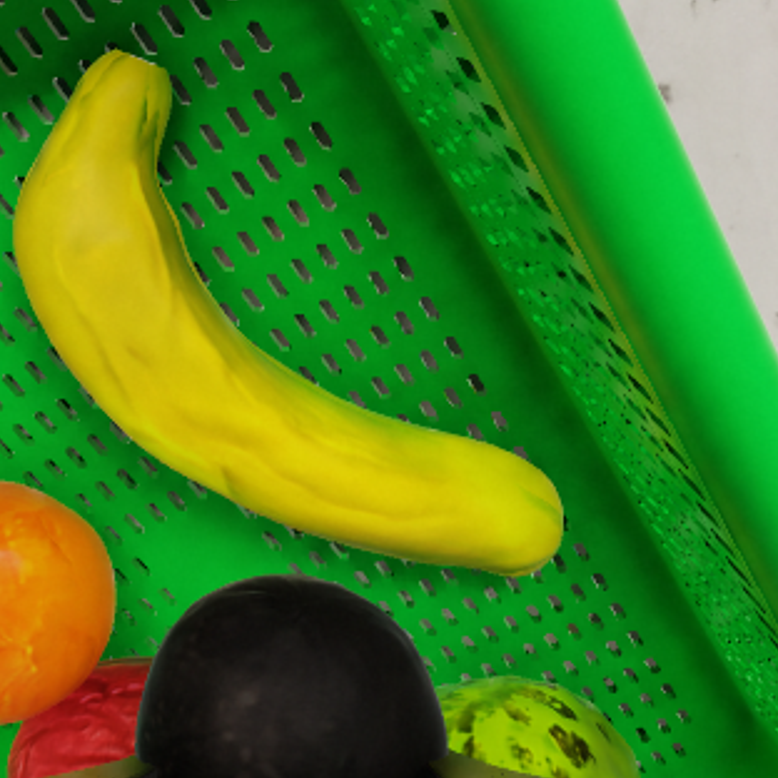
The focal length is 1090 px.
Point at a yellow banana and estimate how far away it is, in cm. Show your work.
Pixel: (195, 362)
Endpoints: (44, 145), (439, 565)
Apparent size = √((439 - 44)² + (565 - 145)²) = 577 px
Physical size ≈ 12.1 cm
Distance from the camera = focal length × physical size / apparent size = 1090 × 12.1 / 577 = 22.9 cm
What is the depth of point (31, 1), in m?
0.214
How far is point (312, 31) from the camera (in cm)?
21.8
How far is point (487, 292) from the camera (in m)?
0.247
